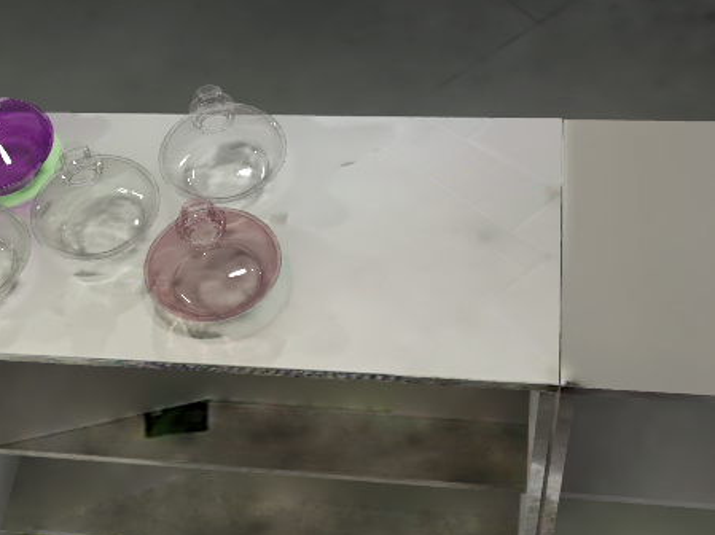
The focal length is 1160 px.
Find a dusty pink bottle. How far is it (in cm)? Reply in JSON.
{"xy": [226, 249], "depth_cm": 118.4}
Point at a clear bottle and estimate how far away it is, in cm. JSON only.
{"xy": [83, 183], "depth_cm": 122.6}
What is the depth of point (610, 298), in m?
1.181
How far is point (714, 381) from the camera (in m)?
1.111
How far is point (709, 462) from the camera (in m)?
1.352
